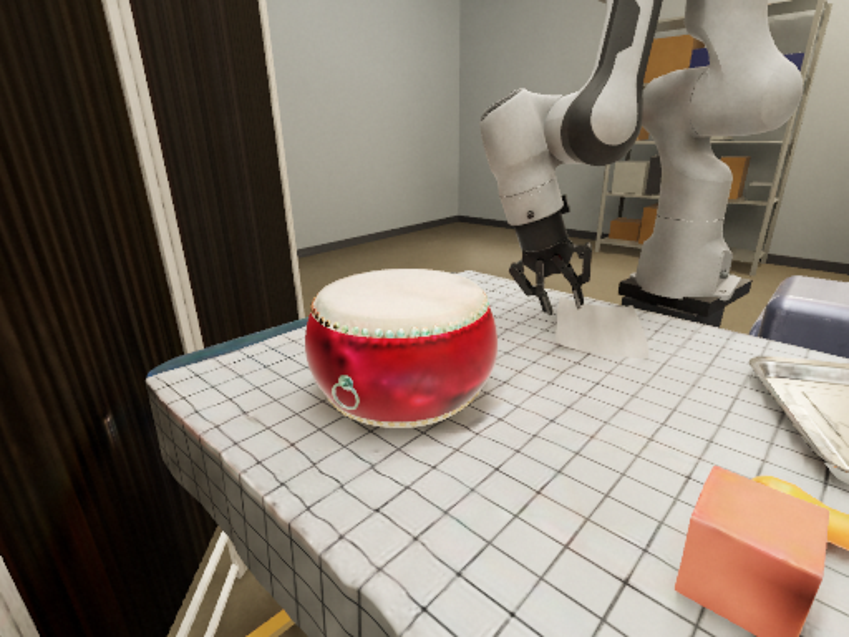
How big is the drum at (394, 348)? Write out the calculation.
True size ≈ 21.6 cm
Edges: (305, 348), (497, 348)
Size in the image = 497 − 305 = 192 px
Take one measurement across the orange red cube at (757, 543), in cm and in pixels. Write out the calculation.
True size ≈ 9.5 cm
Edges: (728, 620), (778, 491)
Size in the image = √((778 − 728)² + (620 − 491)²) = 138 px
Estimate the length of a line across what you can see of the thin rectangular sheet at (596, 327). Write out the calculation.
True size ≈ 13.9 cm
Edges: (557, 322), (644, 333)
Size in the image = √((644 − 557)² + (333 − 322)²) = 88 px
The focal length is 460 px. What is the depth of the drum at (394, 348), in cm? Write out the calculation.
Distance = focal length × true size / size in the image = 460 × 21.6 / 192 = 51.8 cm
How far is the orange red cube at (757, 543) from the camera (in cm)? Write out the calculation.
Distance = focal length × true size / size in the image = 460 × 9.5 / 138 = 31.7 cm
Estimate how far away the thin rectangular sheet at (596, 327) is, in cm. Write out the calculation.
Distance = focal length × true size / size in the image = 460 × 13.9 / 88 = 72.7 cm
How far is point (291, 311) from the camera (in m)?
1.42
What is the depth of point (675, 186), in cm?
81.5
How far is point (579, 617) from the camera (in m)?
0.32
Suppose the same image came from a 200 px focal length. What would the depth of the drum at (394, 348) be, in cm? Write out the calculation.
Distance = focal length × true size / size in the image = 200 × 21.6 / 192 = 22.5 cm
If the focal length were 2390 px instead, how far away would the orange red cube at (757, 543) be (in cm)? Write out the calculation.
Distance = focal length × true size / size in the image = 2390 × 9.5 / 138 = 164.5 cm
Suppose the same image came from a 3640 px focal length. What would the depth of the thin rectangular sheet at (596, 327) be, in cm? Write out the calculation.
Distance = focal length × true size / size in the image = 3640 × 13.9 / 88 = 575.0 cm
